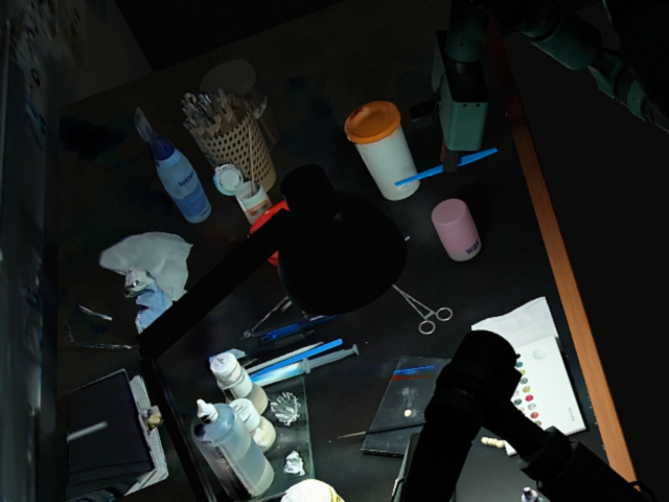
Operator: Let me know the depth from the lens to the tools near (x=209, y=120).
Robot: About 7.7 feet.
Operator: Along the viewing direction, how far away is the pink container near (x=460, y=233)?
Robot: About 7.1 feet.
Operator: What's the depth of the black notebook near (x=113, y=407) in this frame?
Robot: About 7.2 feet.
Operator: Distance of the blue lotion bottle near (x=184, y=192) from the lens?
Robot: About 7.9 feet.
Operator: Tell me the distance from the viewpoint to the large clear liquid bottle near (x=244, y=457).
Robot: About 6.5 feet.
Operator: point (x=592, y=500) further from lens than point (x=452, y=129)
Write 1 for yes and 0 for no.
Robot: 0
